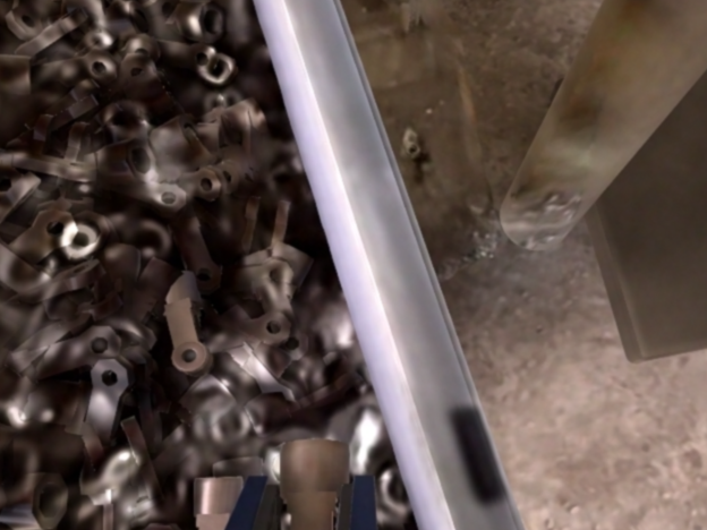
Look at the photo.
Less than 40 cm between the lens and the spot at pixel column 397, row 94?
No.
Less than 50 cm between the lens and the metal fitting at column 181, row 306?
Yes.
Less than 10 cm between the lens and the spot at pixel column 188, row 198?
No.
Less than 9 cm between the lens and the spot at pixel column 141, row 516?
No.
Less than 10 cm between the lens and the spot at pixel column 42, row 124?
No.
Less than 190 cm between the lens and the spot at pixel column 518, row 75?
Yes.
